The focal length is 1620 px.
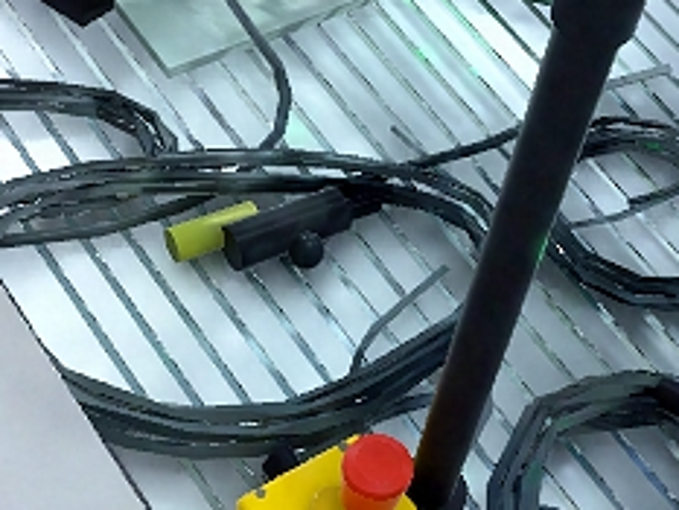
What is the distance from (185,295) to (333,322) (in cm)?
9.1

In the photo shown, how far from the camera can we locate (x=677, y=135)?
108.9cm

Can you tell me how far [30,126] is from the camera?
41.26 inches

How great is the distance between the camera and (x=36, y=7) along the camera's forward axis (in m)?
1.113

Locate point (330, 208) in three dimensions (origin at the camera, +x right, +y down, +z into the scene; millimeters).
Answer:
(-5, -29, 1001)

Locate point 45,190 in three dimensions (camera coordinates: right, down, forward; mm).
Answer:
(-176, -38, 983)

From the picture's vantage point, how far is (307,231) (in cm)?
99.5

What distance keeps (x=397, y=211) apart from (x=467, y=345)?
11.07 inches

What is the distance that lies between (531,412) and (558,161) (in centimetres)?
29.3

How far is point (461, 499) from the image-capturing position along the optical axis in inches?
35.50

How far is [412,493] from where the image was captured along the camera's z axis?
35.17 inches

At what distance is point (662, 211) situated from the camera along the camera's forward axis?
42.30 inches

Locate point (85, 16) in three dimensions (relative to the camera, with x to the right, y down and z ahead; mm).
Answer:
(-170, -160, 1100)

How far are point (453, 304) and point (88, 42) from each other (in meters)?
0.309

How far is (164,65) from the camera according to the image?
108.3 cm

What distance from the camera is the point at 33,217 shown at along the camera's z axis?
0.985 meters
